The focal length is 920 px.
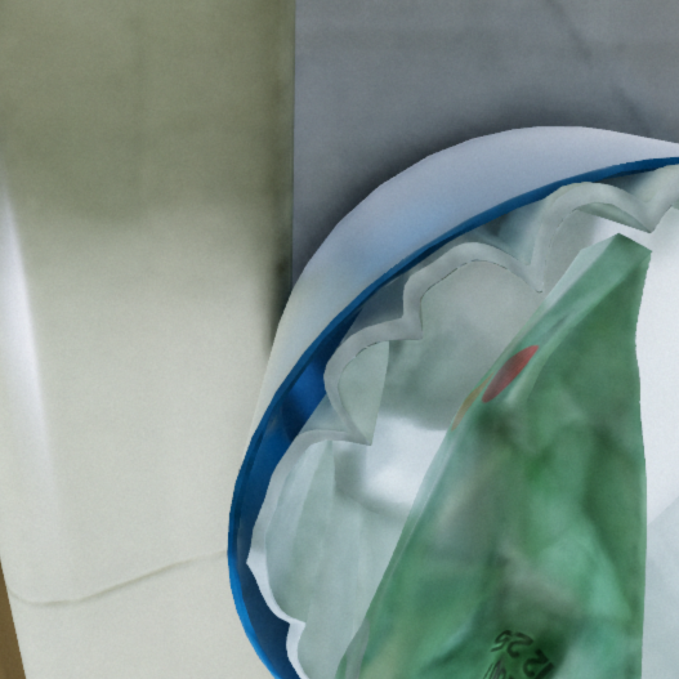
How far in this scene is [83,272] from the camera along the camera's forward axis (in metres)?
0.15

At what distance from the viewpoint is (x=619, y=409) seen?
11.6 centimetres

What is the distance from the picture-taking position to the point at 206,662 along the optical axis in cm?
20.5

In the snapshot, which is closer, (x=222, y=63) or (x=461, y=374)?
(x=222, y=63)

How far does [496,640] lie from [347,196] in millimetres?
88

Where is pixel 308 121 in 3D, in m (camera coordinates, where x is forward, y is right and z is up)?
(0.152, -0.005, 0.036)

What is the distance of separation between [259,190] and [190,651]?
0.11m

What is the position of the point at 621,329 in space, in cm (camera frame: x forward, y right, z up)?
(11.2, 3.5, 0.1)

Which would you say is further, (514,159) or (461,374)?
(461,374)

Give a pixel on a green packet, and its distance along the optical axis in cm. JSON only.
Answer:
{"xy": [549, 607], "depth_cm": 9.7}

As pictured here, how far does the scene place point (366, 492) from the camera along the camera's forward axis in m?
0.18

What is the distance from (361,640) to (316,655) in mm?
41

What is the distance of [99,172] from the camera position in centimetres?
14.3

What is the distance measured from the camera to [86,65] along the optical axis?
0.443 feet

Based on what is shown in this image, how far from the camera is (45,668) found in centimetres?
18.9

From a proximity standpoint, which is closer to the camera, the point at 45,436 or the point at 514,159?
the point at 514,159

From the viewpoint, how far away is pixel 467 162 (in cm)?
13.8

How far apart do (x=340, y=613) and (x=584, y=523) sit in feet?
0.21
